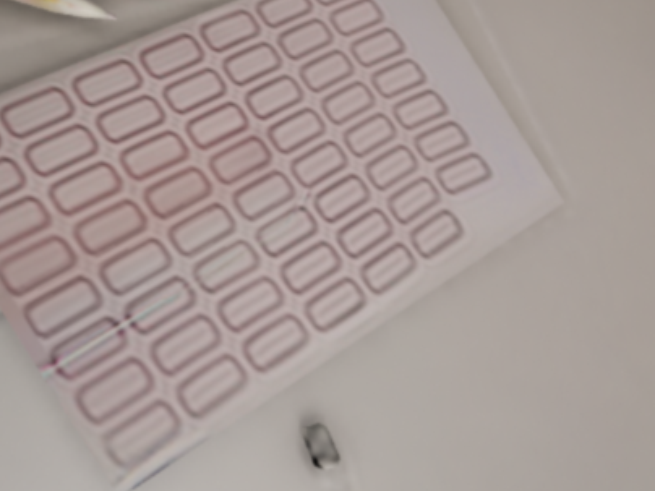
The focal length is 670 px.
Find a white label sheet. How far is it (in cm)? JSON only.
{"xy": [393, 157], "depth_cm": 24.2}
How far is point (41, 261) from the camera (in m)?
0.195
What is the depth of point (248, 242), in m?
0.216
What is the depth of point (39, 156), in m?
0.203
